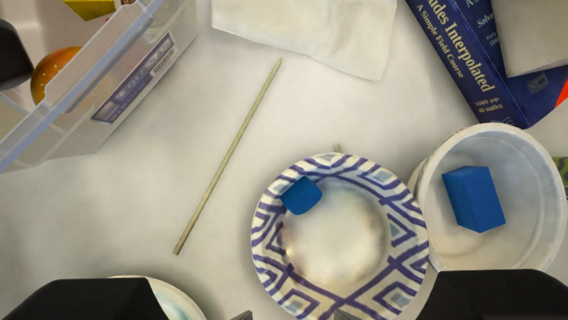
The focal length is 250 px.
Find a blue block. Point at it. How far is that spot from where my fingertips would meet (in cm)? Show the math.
Where the fingertips would meet: at (293, 316), depth ≈ 14.0 cm
Blue block: at (475, 189), depth ≈ 24.4 cm
Forward = object depth − fingertip depth = 24.4 − 14.0 = 10.4 cm
Right of the fingertips ≈ 18.3 cm
Down from the fingertips ≈ -6.0 cm
Straight-line distance = √(forward² + right² + down²) = √(10.4² + 18.3² + (-6.0)²) = 21.9 cm
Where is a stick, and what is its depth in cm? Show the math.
Location: (174, 252)
Opposite edges: (174, 254), (282, 57)
Apparent span = √((282 − 174)² + (254 − 57)²) = 225 px
Physical span ≈ 21.7 cm
Distance from the camera = focal length × physical span ÷ apparent span = 250 × 21.7 ÷ 225 = 24.1 cm
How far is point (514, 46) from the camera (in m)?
0.228
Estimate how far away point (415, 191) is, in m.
0.214
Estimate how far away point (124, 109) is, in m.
0.210
